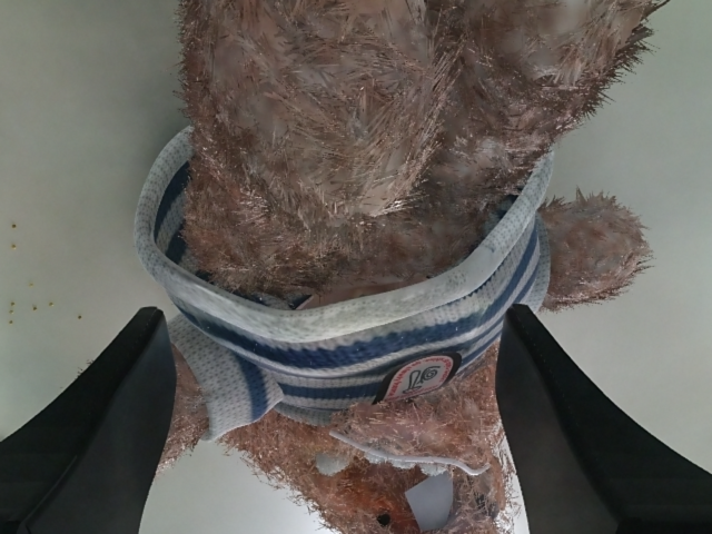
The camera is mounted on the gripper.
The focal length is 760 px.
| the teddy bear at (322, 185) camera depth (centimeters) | 12.3 |
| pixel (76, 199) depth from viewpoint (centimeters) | 27.5 |
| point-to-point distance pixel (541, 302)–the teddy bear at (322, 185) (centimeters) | 17.2 |
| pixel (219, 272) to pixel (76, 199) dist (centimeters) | 9.4 |
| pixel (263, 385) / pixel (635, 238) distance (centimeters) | 14.4 |
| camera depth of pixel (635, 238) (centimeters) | 27.5 |
